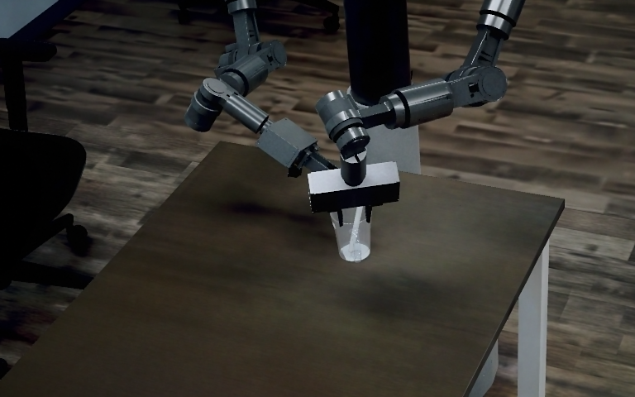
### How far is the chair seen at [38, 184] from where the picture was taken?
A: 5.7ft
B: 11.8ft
B

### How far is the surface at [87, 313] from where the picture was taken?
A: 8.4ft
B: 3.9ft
A

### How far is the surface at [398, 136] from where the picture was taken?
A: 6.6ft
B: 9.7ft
B

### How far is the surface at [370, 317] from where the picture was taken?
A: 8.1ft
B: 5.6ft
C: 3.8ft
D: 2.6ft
A

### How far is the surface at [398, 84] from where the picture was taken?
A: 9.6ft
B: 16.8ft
A

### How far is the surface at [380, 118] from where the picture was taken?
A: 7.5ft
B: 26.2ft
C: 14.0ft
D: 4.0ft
A

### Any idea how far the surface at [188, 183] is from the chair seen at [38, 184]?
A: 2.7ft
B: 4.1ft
A

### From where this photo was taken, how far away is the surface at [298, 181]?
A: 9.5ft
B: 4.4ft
A

